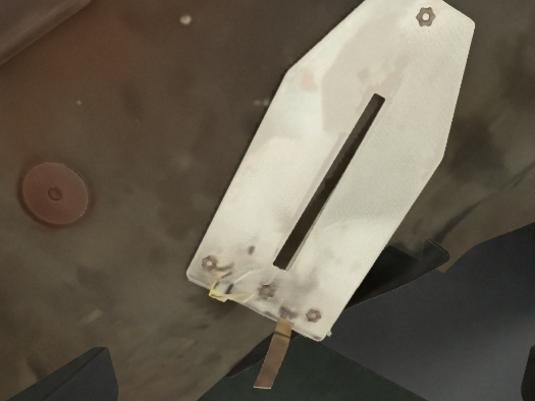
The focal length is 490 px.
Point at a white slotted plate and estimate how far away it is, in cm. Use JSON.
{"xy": [423, 48], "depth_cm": 20.7}
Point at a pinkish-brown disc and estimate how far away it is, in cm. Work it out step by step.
Location: (67, 201)
Endpoints: (31, 168), (79, 216)
Apparent span = √((79 − 31)² + (216 − 168)²) = 68 px
Actual span ≈ 3.0 cm
Distance = focal length × actual span / apparent span = 490 × 3.0 / 68 = 21.6 cm
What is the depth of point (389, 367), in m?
0.597
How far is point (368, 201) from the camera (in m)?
0.230
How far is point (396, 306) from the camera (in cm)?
56.9
